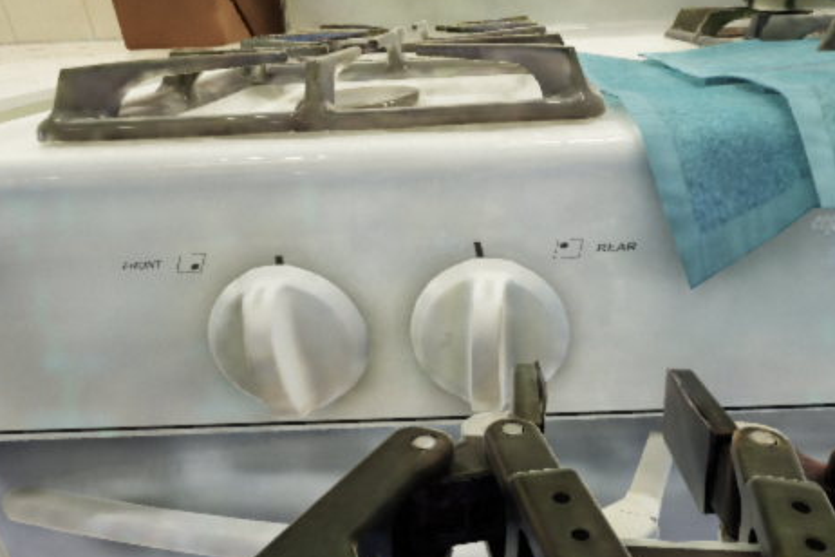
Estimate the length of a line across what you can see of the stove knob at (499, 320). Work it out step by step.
True size: about 5.5 cm
Edge pixels: (437, 383), (542, 278)
Apparent size = sqrt((542 - 437)^2 + (383 - 278)^2) = 148 px
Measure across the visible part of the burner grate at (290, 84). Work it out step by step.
True size: about 23.9 cm
Edge pixels: (54, 96), (583, 70)
Apparent size = sqrt((583 - 54)^2 + (96 - 70)^2) = 530 px
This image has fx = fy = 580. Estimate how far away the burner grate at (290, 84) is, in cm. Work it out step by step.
Distance from the camera = focal length * true size / apparent size = 580 * 23.9 / 530 = 26.2 cm
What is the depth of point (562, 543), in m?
0.08
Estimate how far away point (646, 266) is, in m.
0.22
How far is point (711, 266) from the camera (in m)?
0.20
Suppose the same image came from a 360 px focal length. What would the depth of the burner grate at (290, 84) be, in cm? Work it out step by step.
Distance from the camera = focal length * true size / apparent size = 360 * 23.9 / 530 = 16.2 cm
